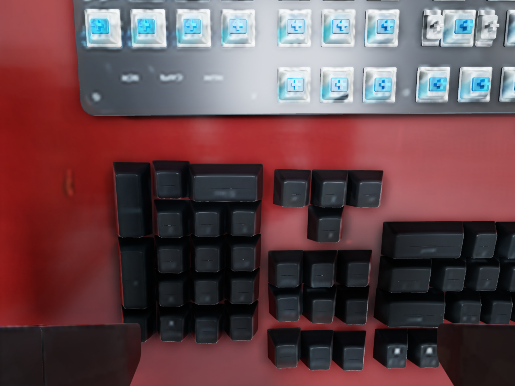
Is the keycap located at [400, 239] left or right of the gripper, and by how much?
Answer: right by 6.3 centimeters
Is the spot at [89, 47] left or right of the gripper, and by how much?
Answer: left by 8.1 centimeters
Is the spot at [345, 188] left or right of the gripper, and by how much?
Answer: right by 3.4 centimeters
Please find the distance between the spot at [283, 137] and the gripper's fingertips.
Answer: 11.6 centimeters
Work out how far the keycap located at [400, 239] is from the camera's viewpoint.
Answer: 23.3 centimeters
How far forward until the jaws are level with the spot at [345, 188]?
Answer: 9.6 centimeters
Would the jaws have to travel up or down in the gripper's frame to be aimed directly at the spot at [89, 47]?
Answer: up
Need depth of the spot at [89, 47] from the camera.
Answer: 19.8 centimeters
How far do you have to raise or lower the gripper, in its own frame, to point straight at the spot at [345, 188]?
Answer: up by 3.6 centimeters
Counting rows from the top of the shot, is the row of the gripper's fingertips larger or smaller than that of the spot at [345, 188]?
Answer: larger
